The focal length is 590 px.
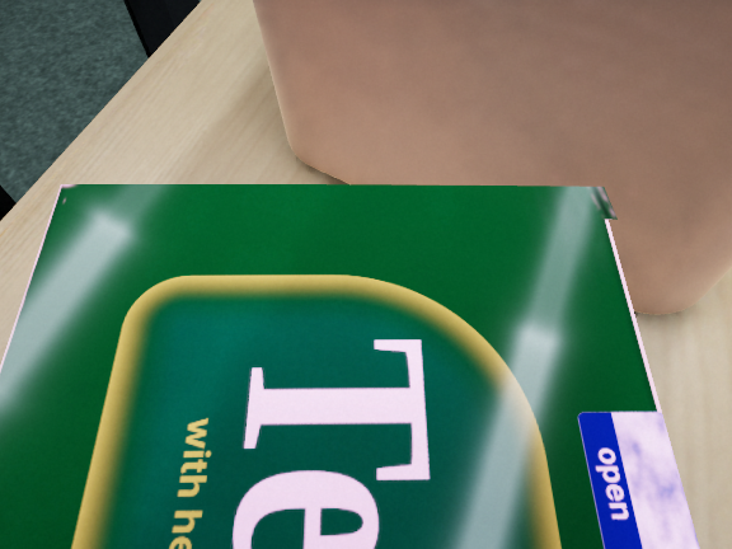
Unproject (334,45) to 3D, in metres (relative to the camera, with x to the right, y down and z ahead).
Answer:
(-0.008, -0.057, 0.147)

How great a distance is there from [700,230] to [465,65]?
64 mm

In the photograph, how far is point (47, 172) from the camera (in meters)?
0.209

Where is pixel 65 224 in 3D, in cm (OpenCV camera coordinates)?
(-3.8, -0.6, 7.6)

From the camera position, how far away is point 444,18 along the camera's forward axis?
0.403 feet

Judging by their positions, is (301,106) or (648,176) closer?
(648,176)

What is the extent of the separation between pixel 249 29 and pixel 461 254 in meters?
0.207

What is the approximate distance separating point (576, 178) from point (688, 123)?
3.0cm

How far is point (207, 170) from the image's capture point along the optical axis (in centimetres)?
20.7

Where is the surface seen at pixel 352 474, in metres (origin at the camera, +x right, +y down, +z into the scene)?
(-0.001, 0.020, 0.060)

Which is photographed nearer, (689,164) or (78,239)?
(78,239)

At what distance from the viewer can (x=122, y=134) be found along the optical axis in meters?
0.218

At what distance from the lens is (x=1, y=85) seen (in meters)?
1.141

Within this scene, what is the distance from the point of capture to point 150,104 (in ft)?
0.738

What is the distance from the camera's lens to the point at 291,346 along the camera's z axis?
6.8 centimetres

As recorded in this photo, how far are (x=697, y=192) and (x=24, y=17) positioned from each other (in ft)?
4.824

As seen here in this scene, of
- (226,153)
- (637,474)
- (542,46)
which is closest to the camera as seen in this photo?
(637,474)

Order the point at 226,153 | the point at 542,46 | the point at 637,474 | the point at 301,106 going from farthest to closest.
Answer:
1. the point at 226,153
2. the point at 301,106
3. the point at 542,46
4. the point at 637,474

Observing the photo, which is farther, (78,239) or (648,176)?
(648,176)

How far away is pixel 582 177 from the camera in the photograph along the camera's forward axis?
13.7 centimetres

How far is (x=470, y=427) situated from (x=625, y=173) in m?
0.089

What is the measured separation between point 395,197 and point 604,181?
0.248 feet

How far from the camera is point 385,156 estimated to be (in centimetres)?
17.3
